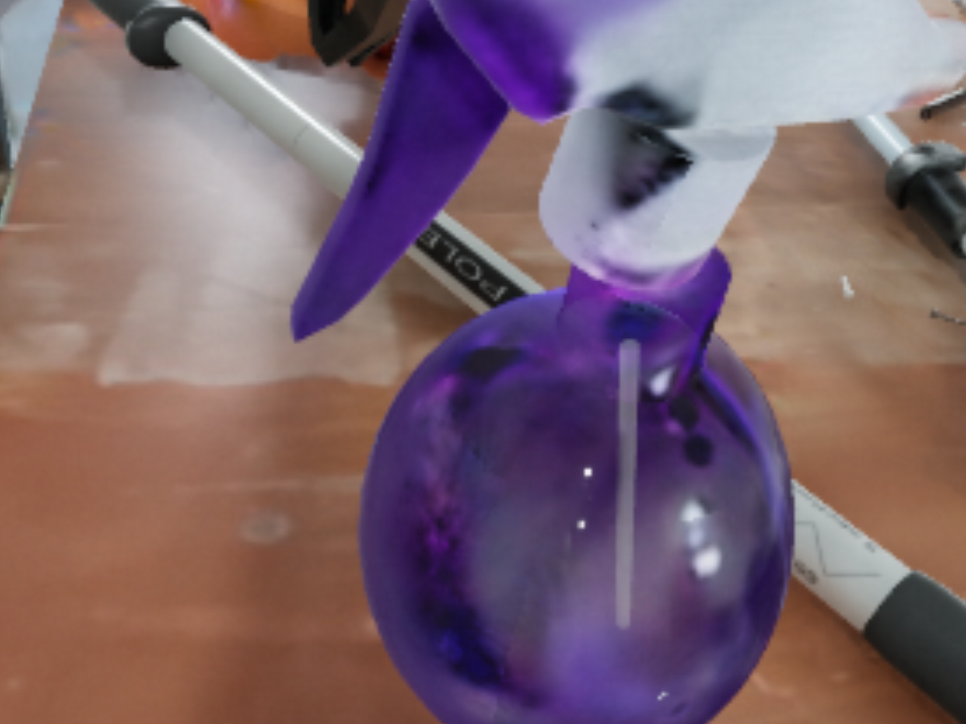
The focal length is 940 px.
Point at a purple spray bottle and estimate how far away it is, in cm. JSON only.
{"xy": [610, 491], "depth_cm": 15.1}
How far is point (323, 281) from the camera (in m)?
0.128
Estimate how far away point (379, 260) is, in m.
0.128
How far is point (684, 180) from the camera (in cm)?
13.1
